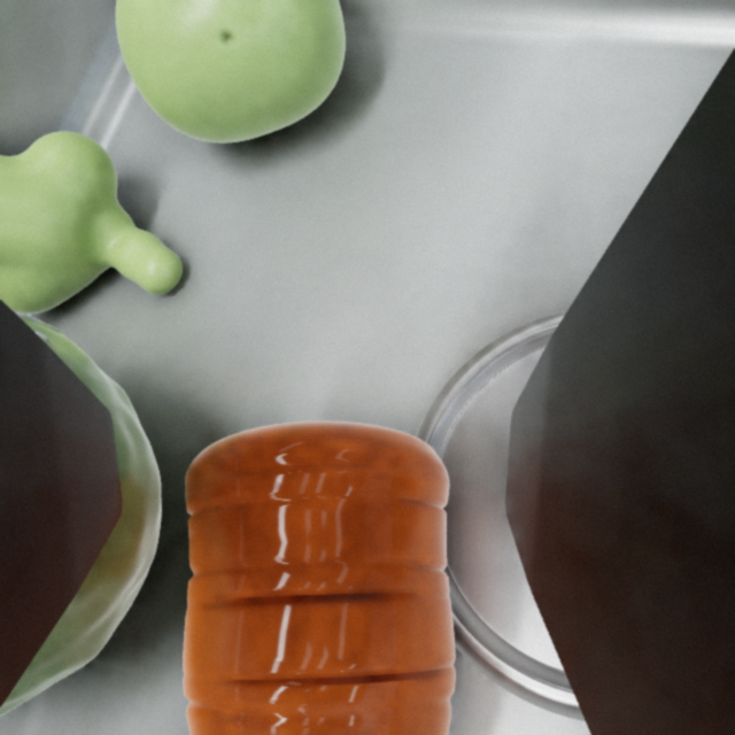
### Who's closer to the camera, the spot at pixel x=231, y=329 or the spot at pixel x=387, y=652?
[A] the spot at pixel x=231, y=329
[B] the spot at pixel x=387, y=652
B

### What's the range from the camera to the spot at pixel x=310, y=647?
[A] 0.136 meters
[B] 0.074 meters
B

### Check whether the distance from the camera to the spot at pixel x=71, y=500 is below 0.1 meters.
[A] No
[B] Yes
B

